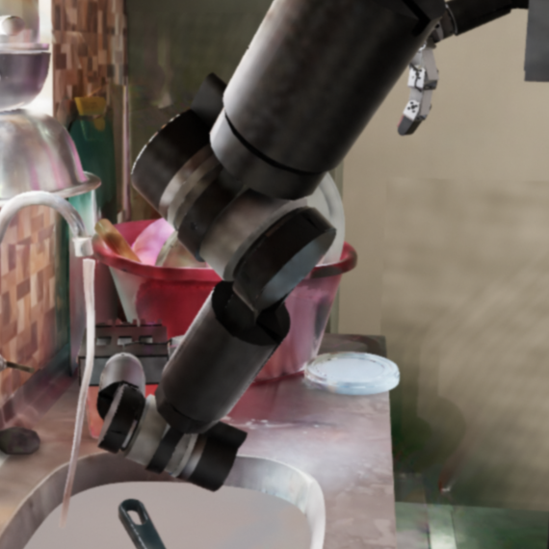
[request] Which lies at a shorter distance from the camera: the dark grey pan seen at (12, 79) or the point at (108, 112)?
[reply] the dark grey pan seen at (12, 79)
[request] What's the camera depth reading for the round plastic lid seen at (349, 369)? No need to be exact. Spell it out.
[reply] five feet
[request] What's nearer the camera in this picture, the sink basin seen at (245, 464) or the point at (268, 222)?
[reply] the point at (268, 222)
